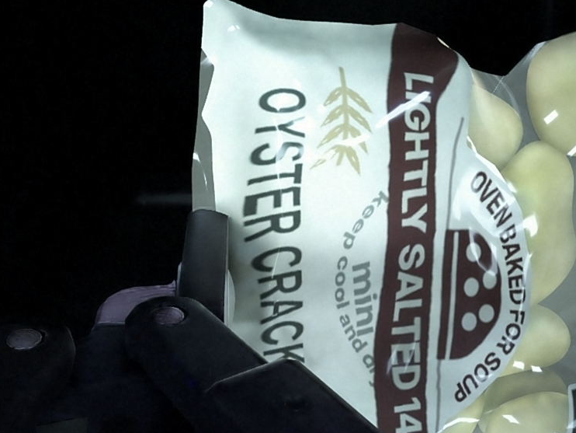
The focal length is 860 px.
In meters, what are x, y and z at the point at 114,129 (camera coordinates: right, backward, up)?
(-0.058, -0.288, 0.029)

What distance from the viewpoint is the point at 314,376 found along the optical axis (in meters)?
0.098

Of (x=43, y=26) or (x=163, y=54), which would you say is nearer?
(x=43, y=26)

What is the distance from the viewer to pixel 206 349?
11.0 centimetres

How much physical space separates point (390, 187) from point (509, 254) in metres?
0.026

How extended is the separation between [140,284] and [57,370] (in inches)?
6.40

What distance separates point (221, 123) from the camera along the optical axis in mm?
145

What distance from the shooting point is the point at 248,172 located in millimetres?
145

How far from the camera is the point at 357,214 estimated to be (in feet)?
0.461

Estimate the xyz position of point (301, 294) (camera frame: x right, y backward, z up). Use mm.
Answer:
(2, -151, -13)

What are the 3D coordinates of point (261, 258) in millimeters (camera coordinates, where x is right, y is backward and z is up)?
(-5, -150, -7)

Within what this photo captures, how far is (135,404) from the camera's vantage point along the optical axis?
114 mm

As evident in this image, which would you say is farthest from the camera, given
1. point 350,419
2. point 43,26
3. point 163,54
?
point 163,54

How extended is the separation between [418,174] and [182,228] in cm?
16.8

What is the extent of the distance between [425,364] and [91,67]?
168 millimetres

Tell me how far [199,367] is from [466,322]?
0.059 metres

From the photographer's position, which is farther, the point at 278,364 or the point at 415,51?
the point at 415,51

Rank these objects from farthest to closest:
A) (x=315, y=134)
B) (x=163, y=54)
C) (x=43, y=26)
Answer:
1. (x=163, y=54)
2. (x=43, y=26)
3. (x=315, y=134)

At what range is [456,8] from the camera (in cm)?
27.6

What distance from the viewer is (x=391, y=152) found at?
0.134 metres

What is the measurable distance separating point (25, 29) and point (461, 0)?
0.135 metres

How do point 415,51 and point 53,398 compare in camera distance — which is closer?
point 53,398

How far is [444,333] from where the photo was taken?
0.149 metres
